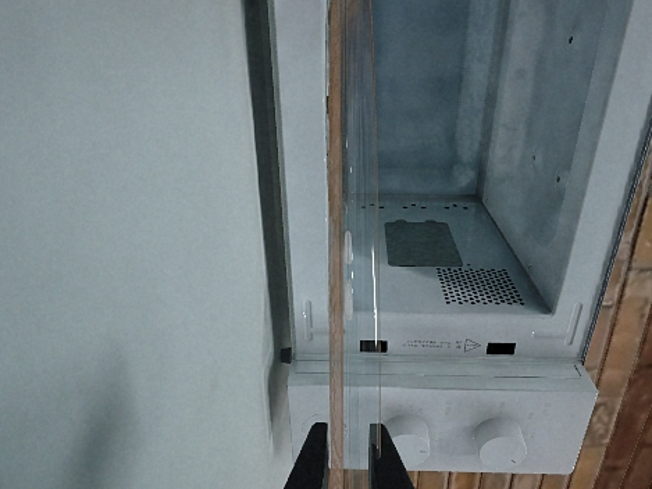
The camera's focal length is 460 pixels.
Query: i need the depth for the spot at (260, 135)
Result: Approx. 13.6 in
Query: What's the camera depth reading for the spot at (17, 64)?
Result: Approx. 4.0 in
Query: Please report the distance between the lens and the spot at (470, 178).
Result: Approx. 22.7 in
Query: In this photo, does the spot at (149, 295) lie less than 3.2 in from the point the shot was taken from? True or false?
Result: False
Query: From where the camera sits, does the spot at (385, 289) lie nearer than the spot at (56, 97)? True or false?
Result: False
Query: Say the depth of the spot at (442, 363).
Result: Approx. 14.8 in
